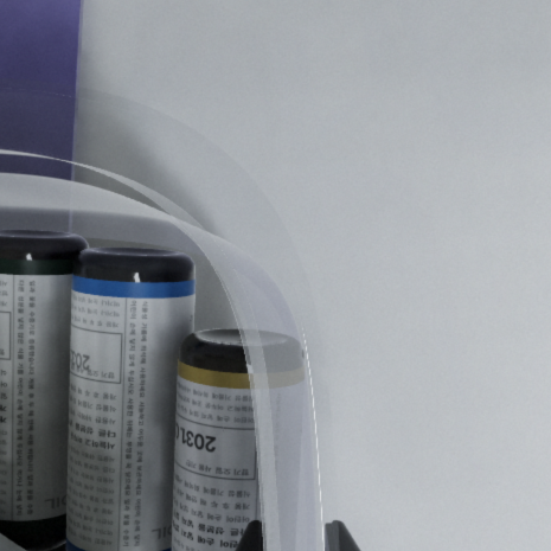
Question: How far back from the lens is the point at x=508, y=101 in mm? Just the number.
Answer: 190

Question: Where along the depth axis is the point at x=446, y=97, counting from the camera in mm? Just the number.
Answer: 193

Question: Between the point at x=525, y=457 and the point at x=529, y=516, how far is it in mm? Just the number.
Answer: 13

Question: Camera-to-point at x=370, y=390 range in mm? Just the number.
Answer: 202

